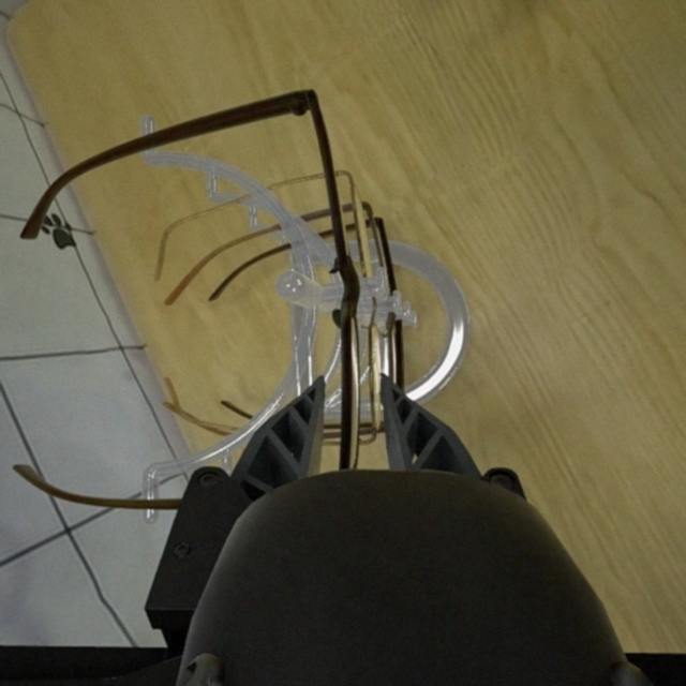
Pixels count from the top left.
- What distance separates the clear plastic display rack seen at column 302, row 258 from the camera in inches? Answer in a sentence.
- From the look of it, the clear plastic display rack seen at column 302, row 258 is 7.6 in from the camera.
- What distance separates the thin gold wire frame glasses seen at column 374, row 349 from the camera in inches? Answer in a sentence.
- From the look of it, the thin gold wire frame glasses seen at column 374, row 349 is 9.6 in from the camera.
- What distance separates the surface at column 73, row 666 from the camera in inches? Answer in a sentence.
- From the look of it, the surface at column 73, row 666 is 3.4 in from the camera.
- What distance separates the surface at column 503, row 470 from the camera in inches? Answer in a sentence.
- From the look of it, the surface at column 503, row 470 is 4.4 in from the camera.
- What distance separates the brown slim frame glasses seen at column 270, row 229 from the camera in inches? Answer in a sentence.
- From the look of it, the brown slim frame glasses seen at column 270, row 229 are 12.3 in from the camera.
